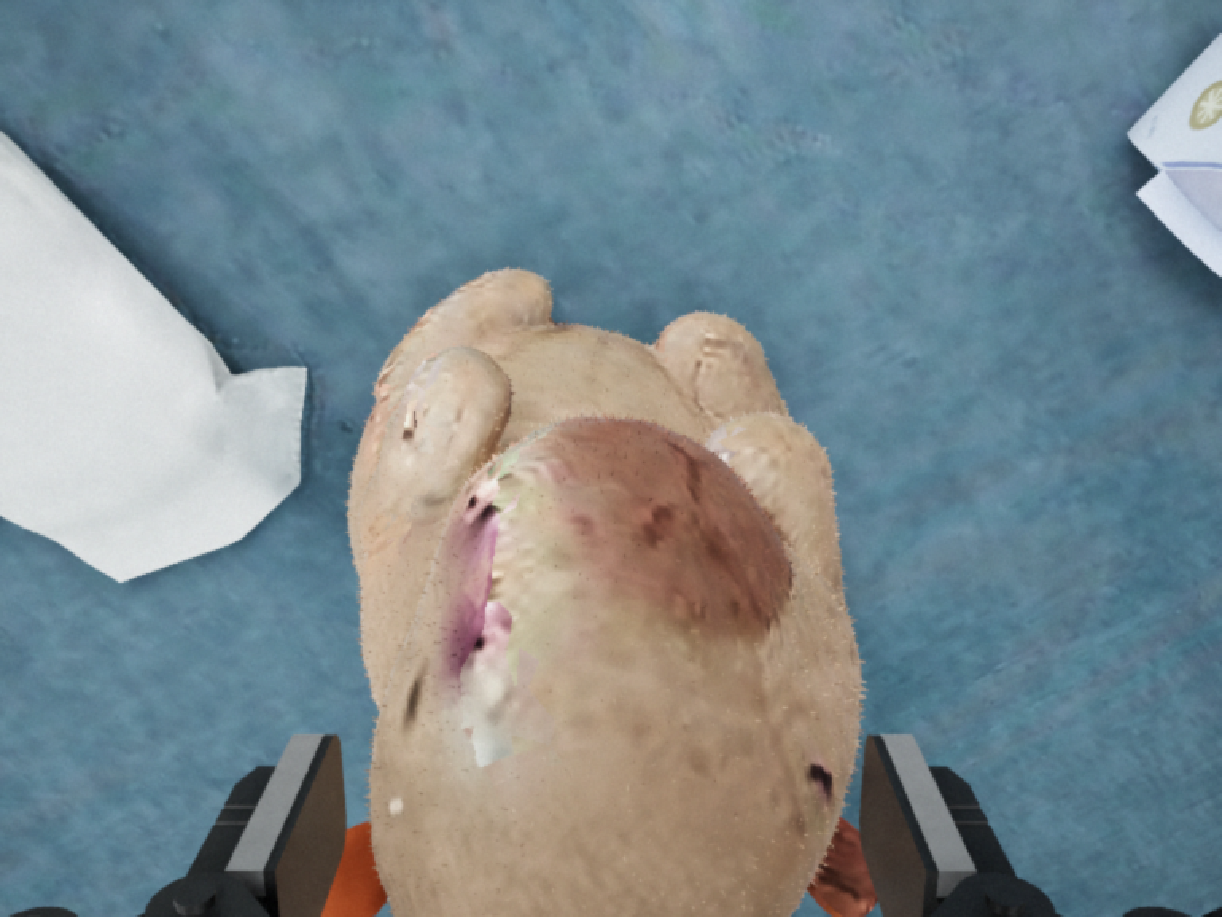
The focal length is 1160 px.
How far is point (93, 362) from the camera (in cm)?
35.3
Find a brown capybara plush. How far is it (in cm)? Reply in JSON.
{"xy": [546, 717], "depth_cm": 18.4}
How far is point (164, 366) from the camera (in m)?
0.36
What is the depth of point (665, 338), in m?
0.34
